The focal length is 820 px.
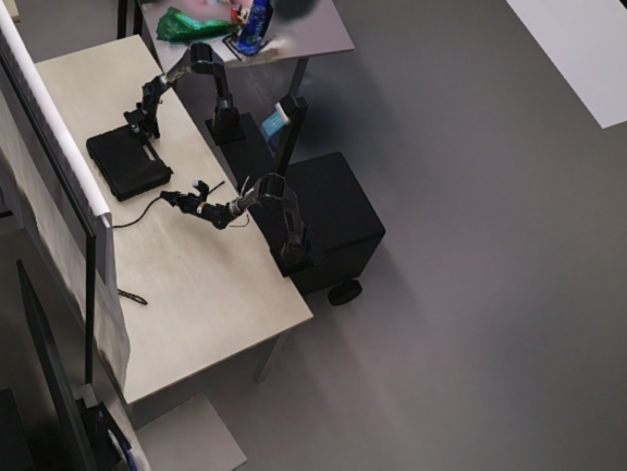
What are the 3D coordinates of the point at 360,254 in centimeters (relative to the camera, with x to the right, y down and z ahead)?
(19.9, 8.0, 345.4)

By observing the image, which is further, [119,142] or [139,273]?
[119,142]

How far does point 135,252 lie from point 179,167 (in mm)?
399

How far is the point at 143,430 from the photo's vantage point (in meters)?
2.812

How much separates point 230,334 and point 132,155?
2.481 feet

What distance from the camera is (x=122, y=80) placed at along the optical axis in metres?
3.174

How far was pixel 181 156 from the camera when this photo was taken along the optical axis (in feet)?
10.032

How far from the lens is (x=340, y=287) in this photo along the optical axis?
3.629 metres

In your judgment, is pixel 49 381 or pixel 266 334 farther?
pixel 266 334

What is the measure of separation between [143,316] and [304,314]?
21.87 inches

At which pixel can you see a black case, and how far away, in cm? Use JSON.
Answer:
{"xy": [131, 156], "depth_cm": 293.8}

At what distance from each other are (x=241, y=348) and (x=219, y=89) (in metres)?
0.911

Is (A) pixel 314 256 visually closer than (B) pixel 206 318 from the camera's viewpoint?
No

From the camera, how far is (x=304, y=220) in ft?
9.910

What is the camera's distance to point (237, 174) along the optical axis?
3056 mm

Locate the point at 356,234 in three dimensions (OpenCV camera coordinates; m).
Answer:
(0.174, -0.002, 3.326)

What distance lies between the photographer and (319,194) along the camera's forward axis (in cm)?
338.6

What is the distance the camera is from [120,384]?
8.344 feet
